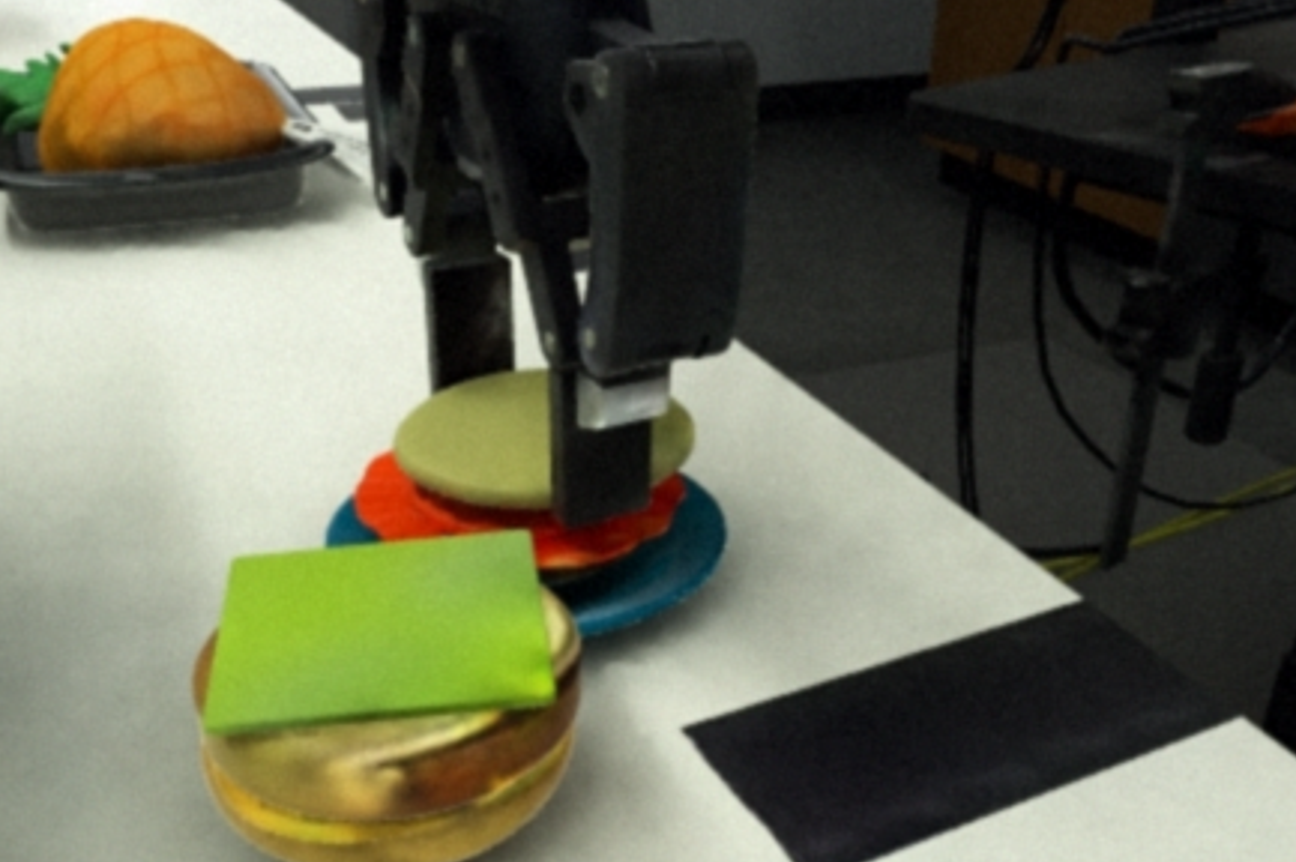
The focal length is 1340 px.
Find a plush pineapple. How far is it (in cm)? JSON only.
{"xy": [112, 97], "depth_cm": 54.9}
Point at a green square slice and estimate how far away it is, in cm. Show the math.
Pixel: (279, 642)
Opposite edges: (216, 646), (544, 616)
Size in pixels = √((544 − 216)² + (646 − 616)²) = 329 px
Real size ≈ 5.7 cm
Depth = focal length × real size / size in pixels = 1340 × 5.7 / 329 = 23.2 cm
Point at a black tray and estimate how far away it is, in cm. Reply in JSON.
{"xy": [148, 190], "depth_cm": 55.3}
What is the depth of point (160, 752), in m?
0.270
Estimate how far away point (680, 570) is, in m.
0.316
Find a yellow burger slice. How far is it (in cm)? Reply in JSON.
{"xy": [237, 797], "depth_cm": 22.2}
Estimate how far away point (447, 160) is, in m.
0.307
